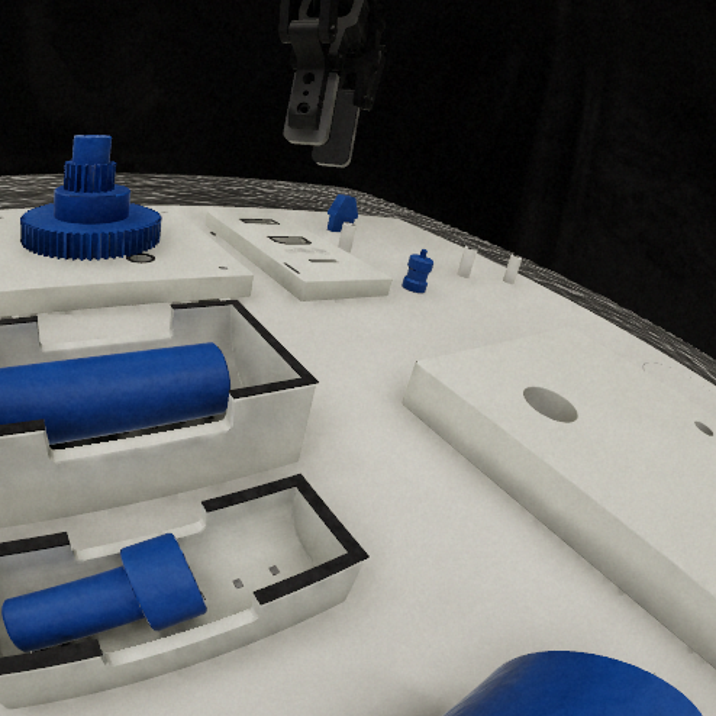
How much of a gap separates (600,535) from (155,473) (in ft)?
0.290

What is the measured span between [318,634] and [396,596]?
0.051 ft

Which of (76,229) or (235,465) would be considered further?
(76,229)

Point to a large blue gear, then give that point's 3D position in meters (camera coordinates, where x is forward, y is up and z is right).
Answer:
(84, 232), at (0.131, 0.044, -0.097)

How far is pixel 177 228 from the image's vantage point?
0.191 meters

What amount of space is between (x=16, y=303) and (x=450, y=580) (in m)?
0.138

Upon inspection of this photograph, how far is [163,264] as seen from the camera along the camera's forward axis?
147mm

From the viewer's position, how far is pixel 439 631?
63mm

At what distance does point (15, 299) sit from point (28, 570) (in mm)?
99

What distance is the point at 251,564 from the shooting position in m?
0.064

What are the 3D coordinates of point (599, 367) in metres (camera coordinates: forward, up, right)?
(0.146, -0.005, 0.089)

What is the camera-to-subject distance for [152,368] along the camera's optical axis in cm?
7.7

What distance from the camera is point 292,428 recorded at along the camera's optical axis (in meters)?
0.085

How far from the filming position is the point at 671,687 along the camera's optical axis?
26 mm

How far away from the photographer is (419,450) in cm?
10.6

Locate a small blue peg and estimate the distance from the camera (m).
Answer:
(418,274), 0.208 m

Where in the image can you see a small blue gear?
(89, 158)

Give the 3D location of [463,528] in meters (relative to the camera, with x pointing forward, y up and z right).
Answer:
(0.085, -0.035, 0.022)

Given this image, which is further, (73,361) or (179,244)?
(179,244)

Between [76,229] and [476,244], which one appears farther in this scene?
[476,244]

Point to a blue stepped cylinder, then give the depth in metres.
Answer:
[116,594], 0.044 metres
